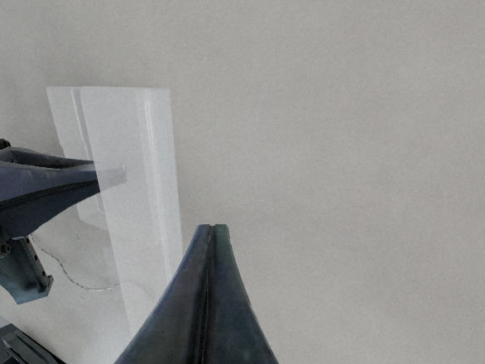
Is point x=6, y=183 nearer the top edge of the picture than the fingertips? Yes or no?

Yes

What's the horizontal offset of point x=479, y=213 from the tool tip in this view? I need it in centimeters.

Right by 10.8 cm

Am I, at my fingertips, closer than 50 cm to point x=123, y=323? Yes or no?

Yes

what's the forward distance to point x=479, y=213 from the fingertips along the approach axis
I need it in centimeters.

0.9 cm

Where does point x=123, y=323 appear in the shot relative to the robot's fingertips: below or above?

Below

